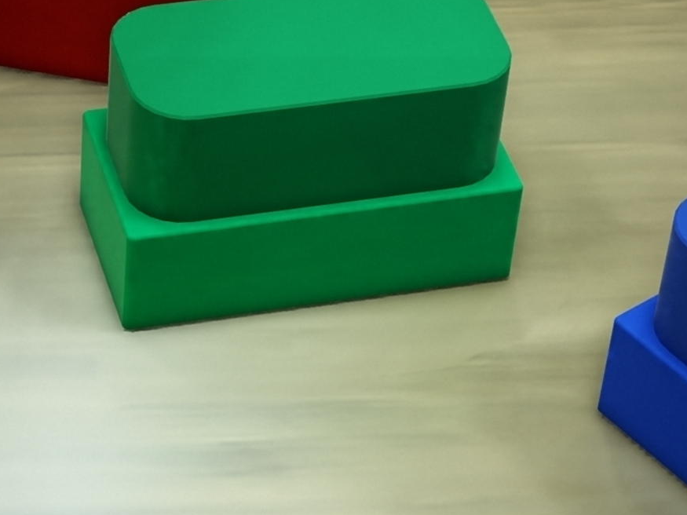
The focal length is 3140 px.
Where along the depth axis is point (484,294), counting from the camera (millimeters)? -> It's roughly 496 millimetres from the lens.
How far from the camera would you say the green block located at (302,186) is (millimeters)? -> Depth: 475 millimetres.
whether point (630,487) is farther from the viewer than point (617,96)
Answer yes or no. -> No
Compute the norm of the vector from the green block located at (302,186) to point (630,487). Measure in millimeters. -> About 67 millimetres, straight-line.
